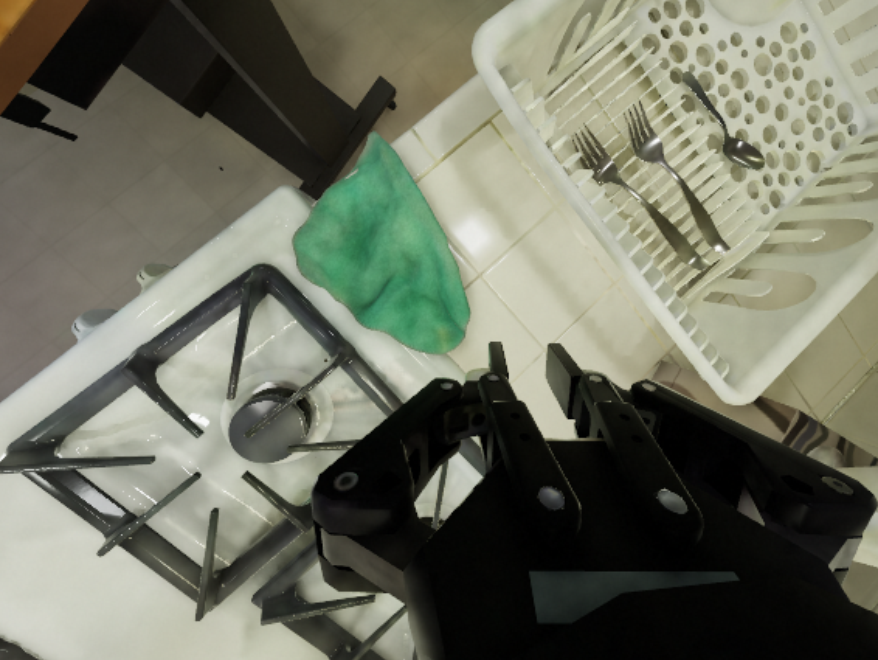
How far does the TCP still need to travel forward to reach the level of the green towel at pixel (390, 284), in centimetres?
11.7 cm
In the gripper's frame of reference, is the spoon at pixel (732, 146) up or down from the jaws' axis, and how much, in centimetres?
up 15.6 cm
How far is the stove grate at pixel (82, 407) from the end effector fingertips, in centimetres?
37.7 cm
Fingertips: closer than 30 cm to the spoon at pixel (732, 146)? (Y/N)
N
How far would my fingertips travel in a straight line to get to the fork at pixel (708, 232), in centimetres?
28.8 cm
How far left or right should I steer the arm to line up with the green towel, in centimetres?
left 10.4 cm
